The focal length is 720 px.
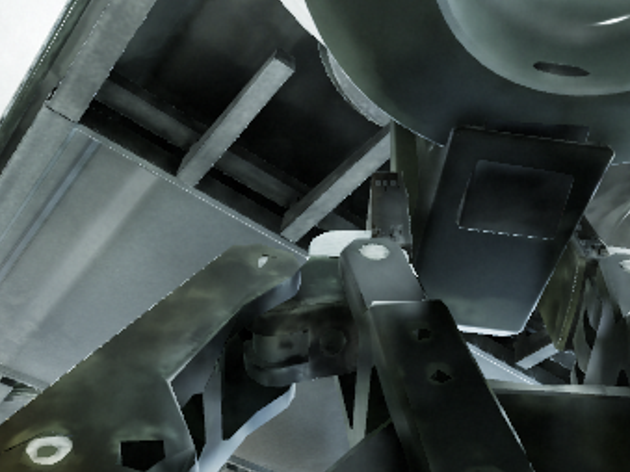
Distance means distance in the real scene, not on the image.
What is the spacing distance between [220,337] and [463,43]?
0.056 metres

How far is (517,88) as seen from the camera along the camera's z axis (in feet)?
0.369

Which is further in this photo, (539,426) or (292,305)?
(292,305)

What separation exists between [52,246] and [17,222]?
26 mm

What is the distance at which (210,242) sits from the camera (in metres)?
0.389

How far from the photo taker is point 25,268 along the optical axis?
16.57 inches

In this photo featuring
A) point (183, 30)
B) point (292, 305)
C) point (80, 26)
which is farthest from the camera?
point (183, 30)

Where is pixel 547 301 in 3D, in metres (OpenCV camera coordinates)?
(0.048, 0.014, 0.148)

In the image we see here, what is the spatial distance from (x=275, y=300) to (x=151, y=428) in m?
0.035

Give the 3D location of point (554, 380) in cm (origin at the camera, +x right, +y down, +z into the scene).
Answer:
(15.8, 9.5, 46.7)

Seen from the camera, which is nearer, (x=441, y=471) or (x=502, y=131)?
(x=441, y=471)

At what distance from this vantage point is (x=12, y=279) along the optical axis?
429mm

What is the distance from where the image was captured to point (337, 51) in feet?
0.366

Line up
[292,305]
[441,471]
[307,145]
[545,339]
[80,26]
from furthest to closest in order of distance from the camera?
[545,339] > [307,145] > [80,26] > [292,305] > [441,471]

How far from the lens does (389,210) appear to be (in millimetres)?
145

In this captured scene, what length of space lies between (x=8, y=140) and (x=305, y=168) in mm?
153

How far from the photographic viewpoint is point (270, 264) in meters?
0.118

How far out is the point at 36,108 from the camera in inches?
14.00

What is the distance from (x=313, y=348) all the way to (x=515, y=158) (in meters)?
0.047

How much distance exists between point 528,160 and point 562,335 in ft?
0.126

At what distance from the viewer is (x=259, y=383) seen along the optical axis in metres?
0.127

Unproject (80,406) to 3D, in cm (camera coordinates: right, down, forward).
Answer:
(-2.7, 2.0, 8.7)

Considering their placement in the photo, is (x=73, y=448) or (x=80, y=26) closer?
(x=73, y=448)
